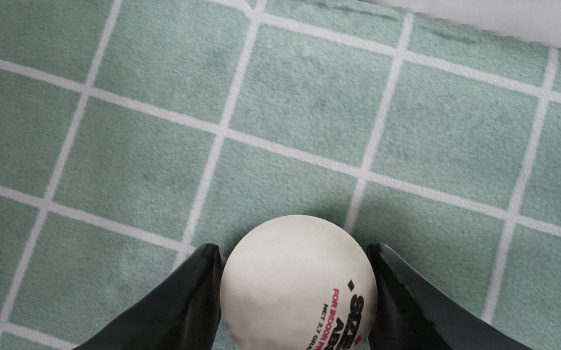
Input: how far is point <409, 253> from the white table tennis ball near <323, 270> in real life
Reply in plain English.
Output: Straight line: 5.0 centimetres.
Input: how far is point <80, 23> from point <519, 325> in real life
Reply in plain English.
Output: Straight line: 17.3 centimetres.
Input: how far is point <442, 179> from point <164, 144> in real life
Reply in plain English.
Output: Straight line: 9.1 centimetres.
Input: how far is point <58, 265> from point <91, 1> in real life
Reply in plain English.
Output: Straight line: 9.0 centimetres.
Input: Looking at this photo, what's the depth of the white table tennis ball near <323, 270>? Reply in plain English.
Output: It's 9.0 centimetres away.
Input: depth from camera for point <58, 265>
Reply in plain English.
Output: 13.2 centimetres from the camera.
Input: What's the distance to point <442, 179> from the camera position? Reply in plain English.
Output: Somewhere near 13.1 centimetres.
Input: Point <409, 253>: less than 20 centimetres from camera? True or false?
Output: True
